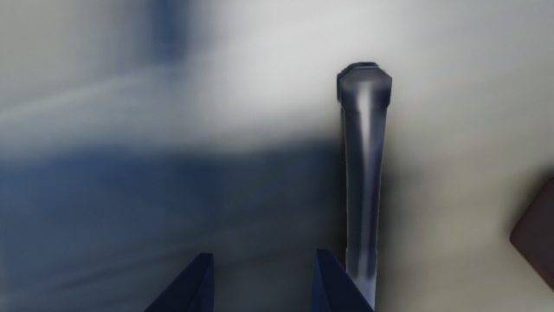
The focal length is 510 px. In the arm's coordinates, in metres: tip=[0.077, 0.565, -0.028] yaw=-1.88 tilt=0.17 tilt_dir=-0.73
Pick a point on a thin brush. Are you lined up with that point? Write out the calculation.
Thin brush: pixel (364, 168)
Where the gripper would land: (262, 236)
Offset right in the image ≈ 0.021 m
Offset up in the image ≈ 0.023 m
Image right, in the arm's axes = (cos(yaw), sin(yaw)) = (cos(-1.88), sin(-1.88)) = (-0.304, -0.953)
Image up, in the arm's axes = (-sin(yaw), cos(yaw)) = (0.953, -0.304)
Move = offset right × image right + offset up × image up = 0.021 × (-0.304, -0.953) + 0.023 × (0.953, -0.304) = (0.016, -0.027) m
Target = tip + move = (0.077, 0.565) + (0.016, -0.027) = (0.093, 0.538) m
Distance to move = √(0.016² + (-0.027)²) = 0.031 m
Lined up (within 0.02 m)? 0.031 ≥ 0.02, so no
